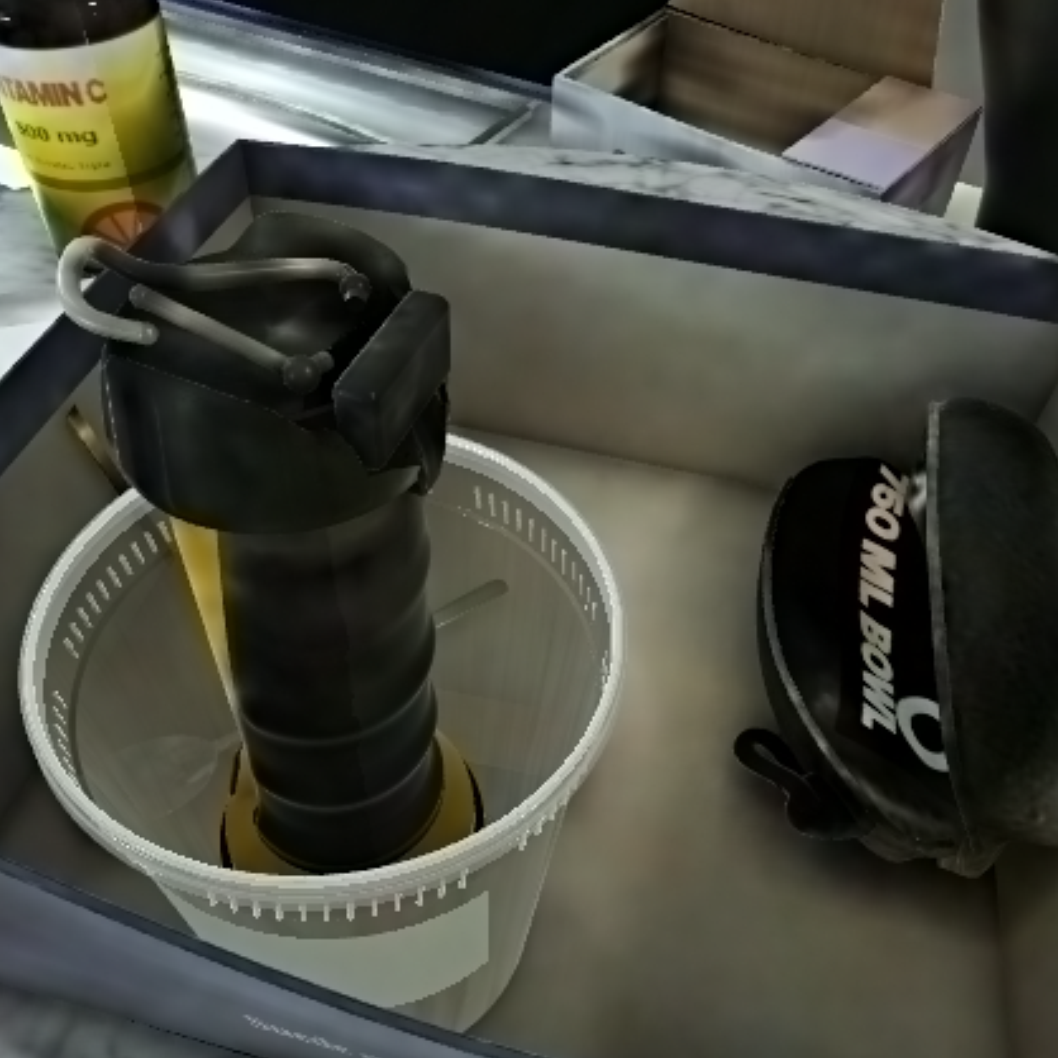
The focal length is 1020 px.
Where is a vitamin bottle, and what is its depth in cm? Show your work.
Pixel: (97, 62)
Edges: (5, 116), (171, 55)
Span in pixels = sqrt((171 - 5)**2 + (116 - 55)**2) = 177 px
Physical span ~ 8.1 cm
Distance from the camera = focal length * physical span / span in pixels = 1020 * 8.1 / 177 = 46.7 cm
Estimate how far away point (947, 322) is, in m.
0.355
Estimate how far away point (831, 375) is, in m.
0.381
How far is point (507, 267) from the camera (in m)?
0.388
